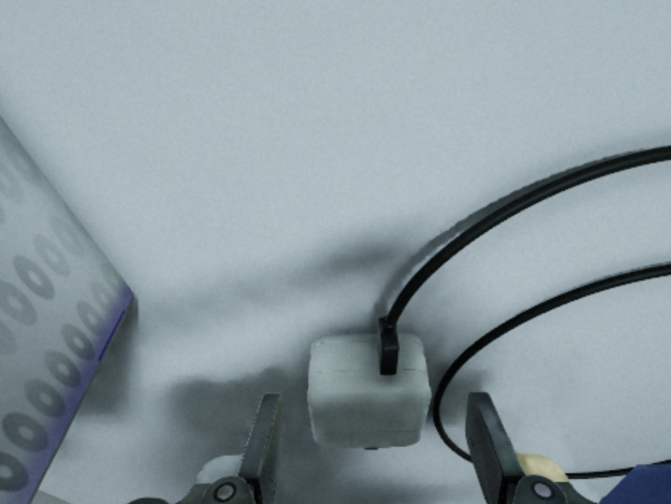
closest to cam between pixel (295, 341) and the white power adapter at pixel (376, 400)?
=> the white power adapter at pixel (376, 400)
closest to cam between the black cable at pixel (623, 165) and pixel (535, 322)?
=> the black cable at pixel (623, 165)
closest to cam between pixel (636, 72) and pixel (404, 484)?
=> pixel (636, 72)
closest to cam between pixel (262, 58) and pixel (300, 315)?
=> pixel (262, 58)
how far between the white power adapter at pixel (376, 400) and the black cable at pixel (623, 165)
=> 10.2 centimetres
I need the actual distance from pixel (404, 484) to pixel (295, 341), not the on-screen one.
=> 16.8 centimetres
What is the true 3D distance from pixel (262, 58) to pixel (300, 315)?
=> 9.0 centimetres
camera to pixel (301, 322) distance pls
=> 15.3 centimetres
